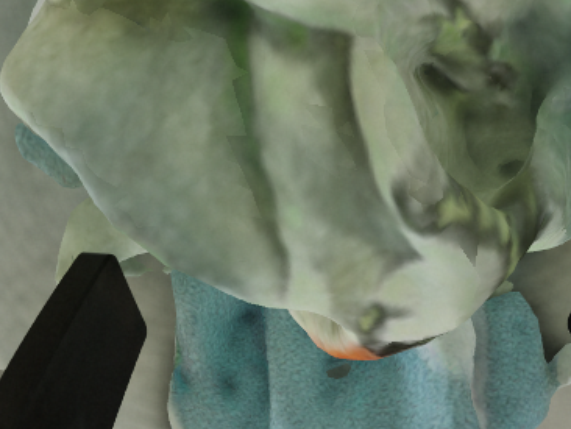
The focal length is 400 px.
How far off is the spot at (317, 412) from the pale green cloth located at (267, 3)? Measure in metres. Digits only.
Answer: 0.159
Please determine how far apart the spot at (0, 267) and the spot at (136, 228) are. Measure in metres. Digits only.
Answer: 0.155
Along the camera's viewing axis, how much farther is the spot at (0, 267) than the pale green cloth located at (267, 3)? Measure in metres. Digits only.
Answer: 0.108
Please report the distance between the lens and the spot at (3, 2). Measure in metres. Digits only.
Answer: 0.149
